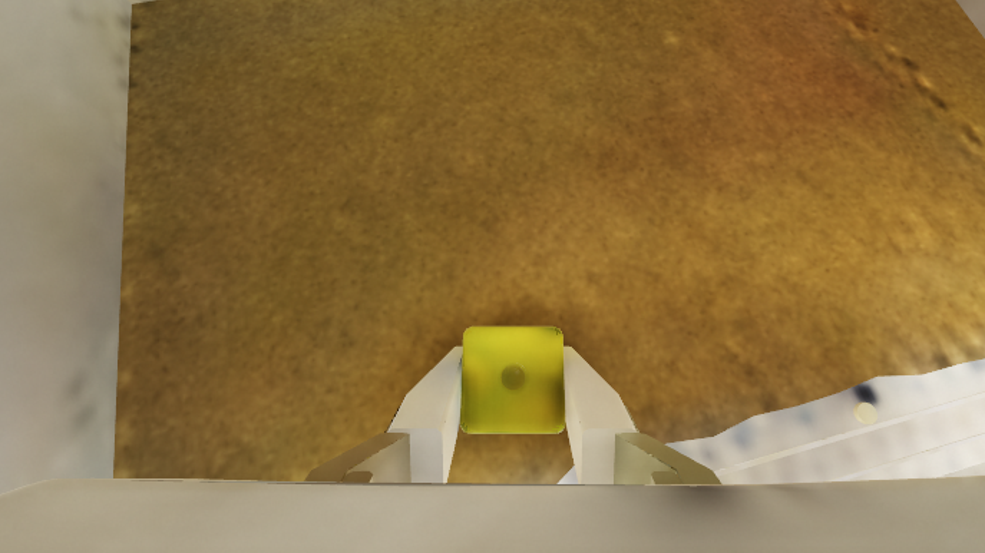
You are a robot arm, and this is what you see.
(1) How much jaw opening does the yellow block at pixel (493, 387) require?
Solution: Around 0.035 m.
